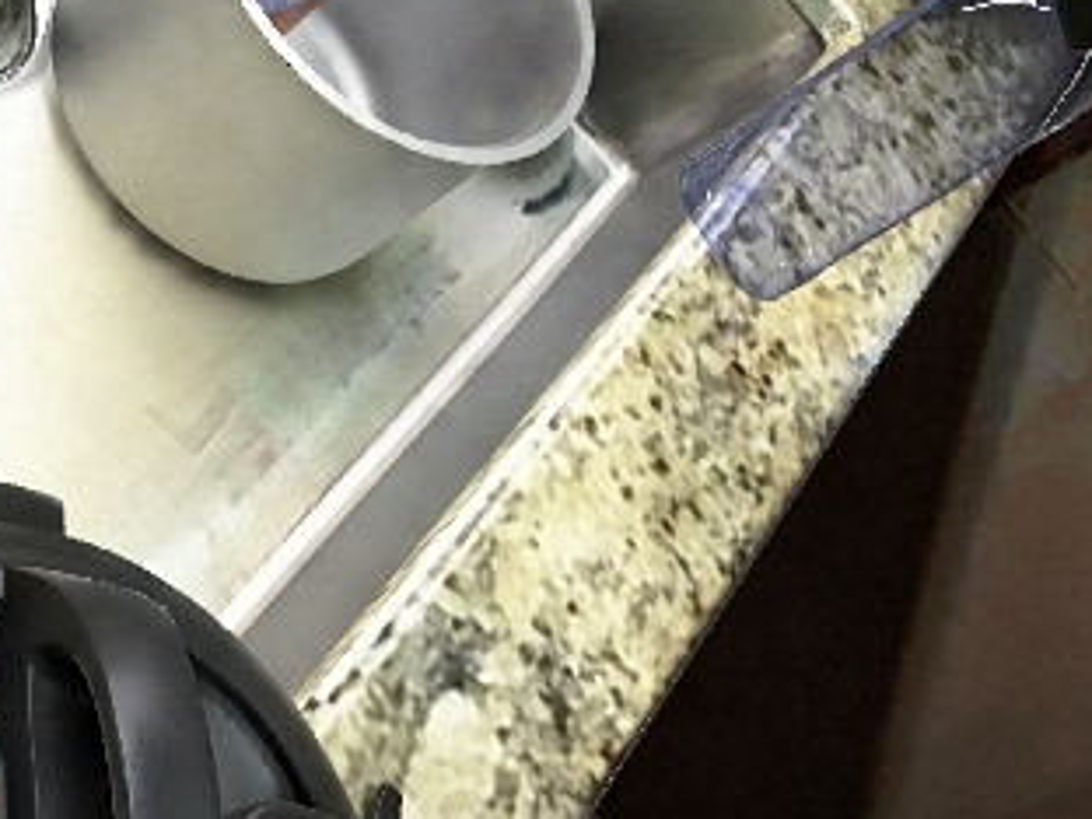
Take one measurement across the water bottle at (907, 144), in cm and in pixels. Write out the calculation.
Actual span ≈ 5.8 cm
Edge pixels: (850, 49), (941, 199)
Apparent span = √((941 − 850)² + (199 − 49)²) = 175 px
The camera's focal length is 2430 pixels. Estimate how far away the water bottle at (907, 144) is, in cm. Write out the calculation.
Distance from the camera = focal length × actual span / apparent span = 2430 × 5.8 / 175 = 80.5 cm
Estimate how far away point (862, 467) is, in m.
1.50
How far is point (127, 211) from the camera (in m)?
1.01
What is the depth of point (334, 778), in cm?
67.5
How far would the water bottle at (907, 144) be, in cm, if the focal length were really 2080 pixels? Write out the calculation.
Distance from the camera = focal length × actual span / apparent span = 2080 × 5.8 / 175 = 68.9 cm
